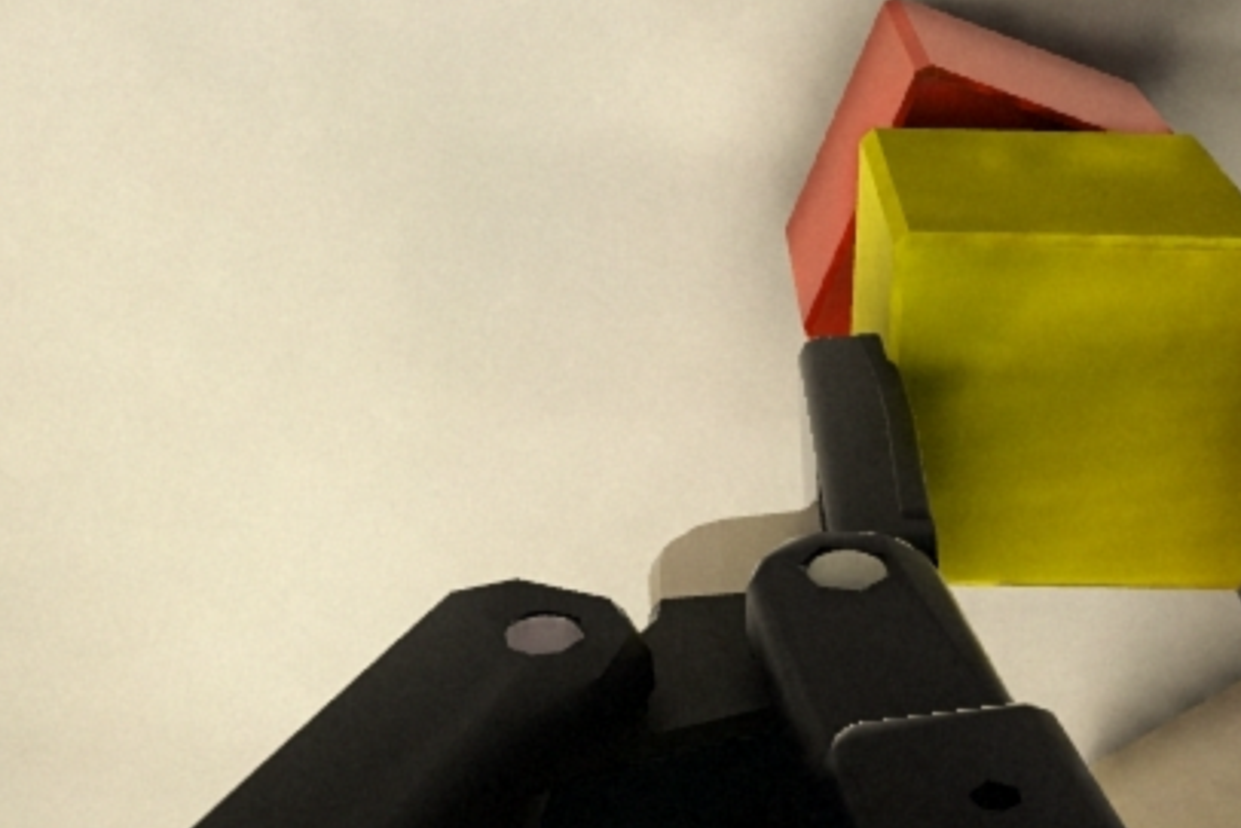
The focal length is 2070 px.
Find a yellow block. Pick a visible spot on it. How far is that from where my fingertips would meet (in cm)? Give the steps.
Where the fingertips would meet: pixel (1052, 432), depth ≈ 17.1 cm
Yellow block: pixel (1049, 429), depth ≈ 16.0 cm
Forward = object depth - fingertip depth = 16.0 - 17.1 = -1.1 cm
Right of the fingertips ≈ -0.2 cm
Down from the fingertips ≈ -0.2 cm
Straight-line distance = √(forward² + right² + down²) = √((-1.1)² + (-0.2)² + (-0.2)²) = 1.1 cm
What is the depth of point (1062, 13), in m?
0.22
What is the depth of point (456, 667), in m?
0.12
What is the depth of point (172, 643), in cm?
23.8
